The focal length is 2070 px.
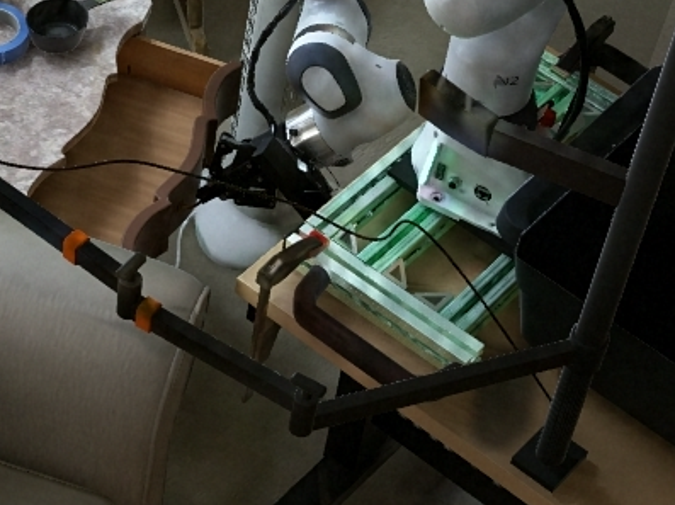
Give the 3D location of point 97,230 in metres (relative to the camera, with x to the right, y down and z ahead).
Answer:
(-0.333, -0.031, 2.866)

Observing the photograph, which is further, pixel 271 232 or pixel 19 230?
pixel 271 232

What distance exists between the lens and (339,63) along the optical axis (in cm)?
269.3

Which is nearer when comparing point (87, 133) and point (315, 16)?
point (315, 16)

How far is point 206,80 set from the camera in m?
3.033

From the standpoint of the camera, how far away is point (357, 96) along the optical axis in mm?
2716

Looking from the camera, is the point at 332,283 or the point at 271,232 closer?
the point at 332,283

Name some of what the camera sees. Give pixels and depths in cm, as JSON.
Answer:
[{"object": "black measuring cup", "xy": [58, 17], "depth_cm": 297.3}, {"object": "wooden chair", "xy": [191, 11], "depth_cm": 366.6}]

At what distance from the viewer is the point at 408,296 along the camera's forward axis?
2458mm

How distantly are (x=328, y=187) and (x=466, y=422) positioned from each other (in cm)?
56.2

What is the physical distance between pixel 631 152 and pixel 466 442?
1.254 ft

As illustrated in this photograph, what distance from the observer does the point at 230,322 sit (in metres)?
3.367

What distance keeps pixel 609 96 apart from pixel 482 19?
49.3cm

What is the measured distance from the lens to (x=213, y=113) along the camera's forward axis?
2926 millimetres

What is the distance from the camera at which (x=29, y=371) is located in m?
2.454

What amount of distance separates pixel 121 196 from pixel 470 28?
2.578 ft

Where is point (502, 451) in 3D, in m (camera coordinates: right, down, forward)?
(0.189, 0.229, 2.376)

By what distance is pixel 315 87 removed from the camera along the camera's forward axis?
2.709m
